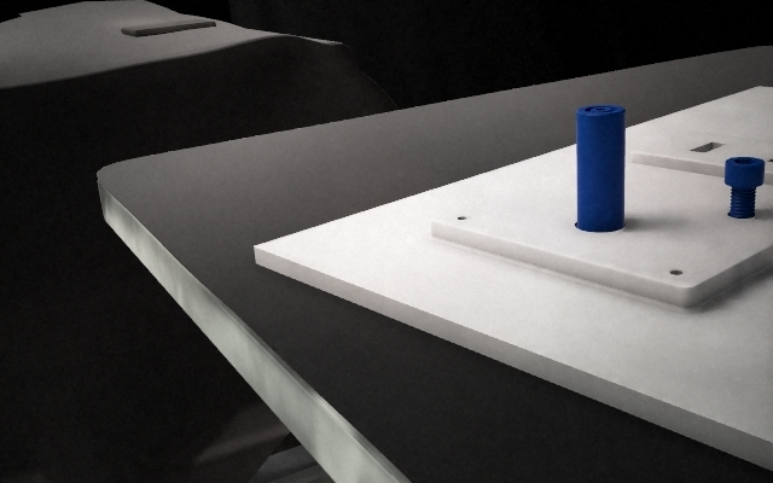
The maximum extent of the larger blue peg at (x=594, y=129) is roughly 1.7 inches.
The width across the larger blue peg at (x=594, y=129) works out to 0.6 inches.
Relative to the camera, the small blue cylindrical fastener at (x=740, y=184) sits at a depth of 12.2 inches.
